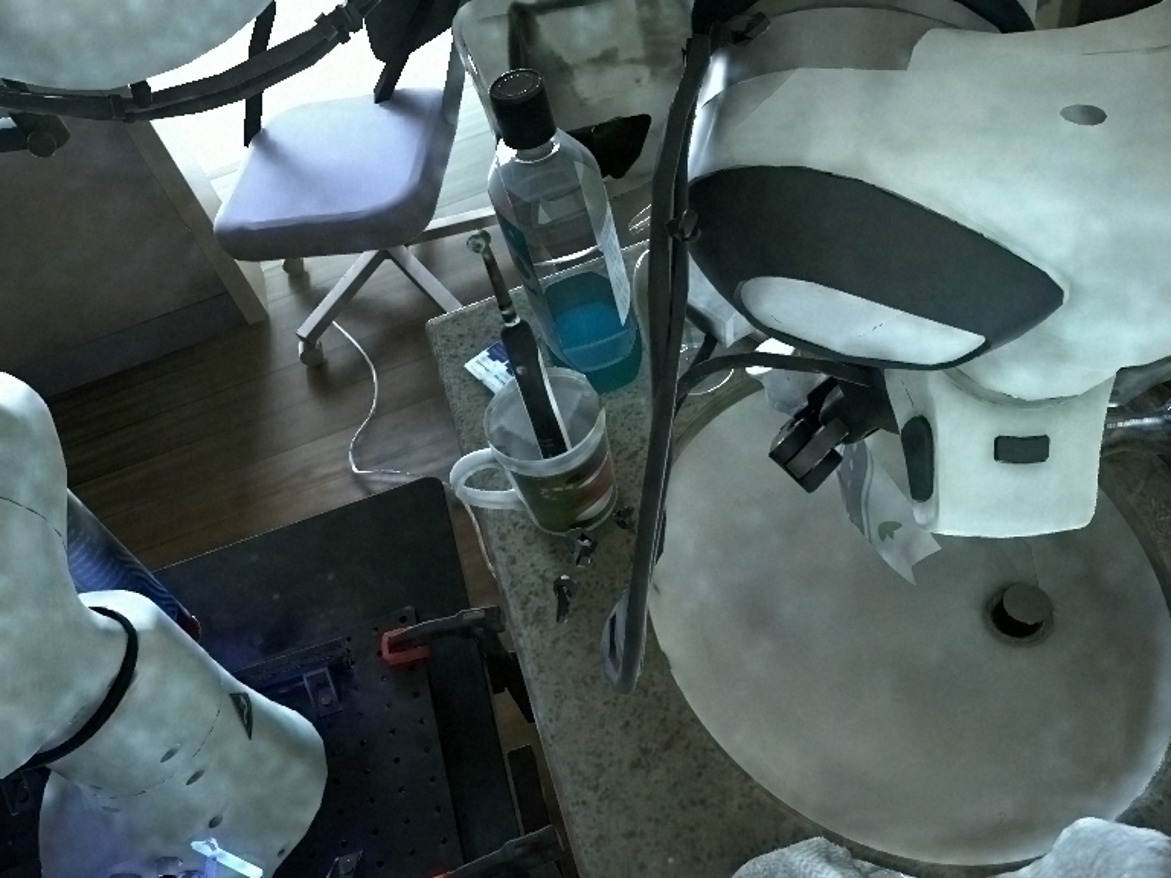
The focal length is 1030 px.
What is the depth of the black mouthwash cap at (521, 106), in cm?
73.0
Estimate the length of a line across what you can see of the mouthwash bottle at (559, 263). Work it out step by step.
Real size ≈ 8.5 cm
Edges: (519, 277), (618, 244)
Size in the image = √((618 - 519)² + (277 - 244)²) = 104 px
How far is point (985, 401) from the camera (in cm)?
36.6
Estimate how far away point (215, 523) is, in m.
2.025
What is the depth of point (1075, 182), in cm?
25.2
